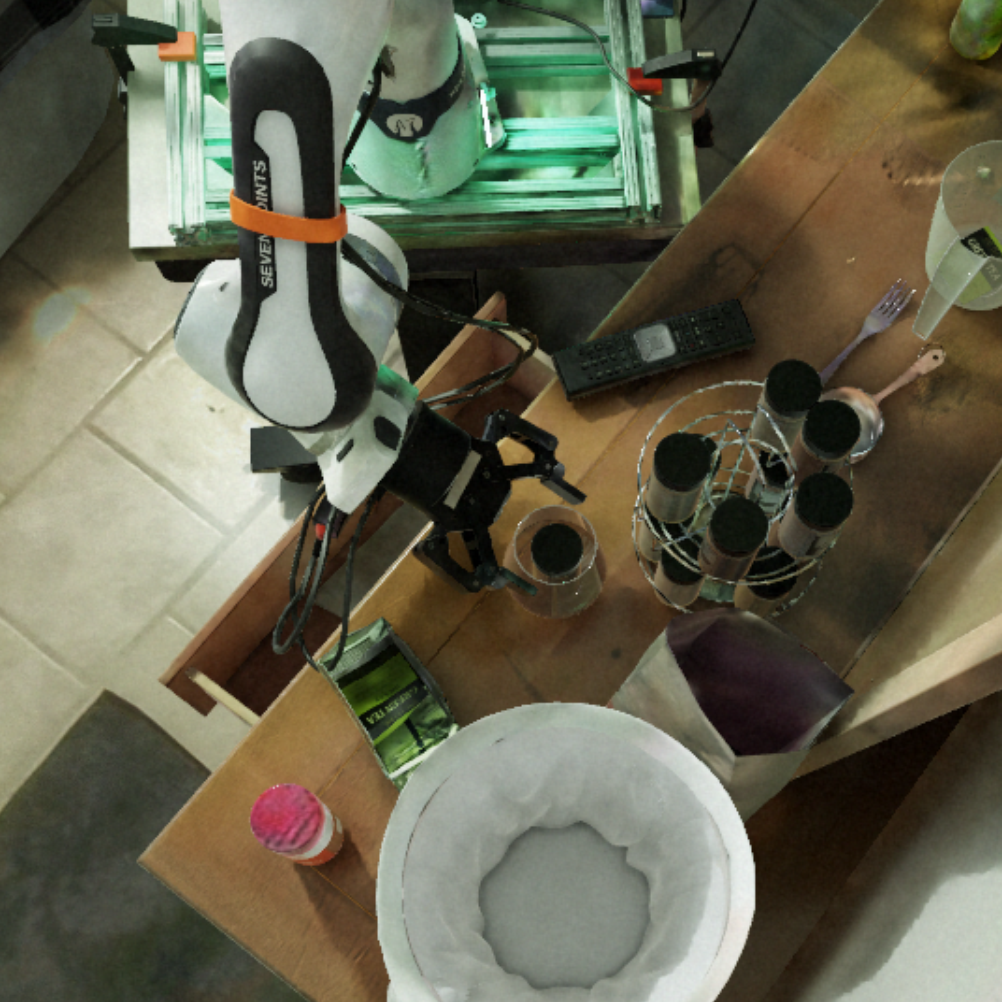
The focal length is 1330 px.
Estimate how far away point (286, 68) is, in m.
0.77
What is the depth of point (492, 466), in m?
1.10
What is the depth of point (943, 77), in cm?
140.0
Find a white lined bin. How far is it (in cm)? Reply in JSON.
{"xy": [529, 950], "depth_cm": 114.2}
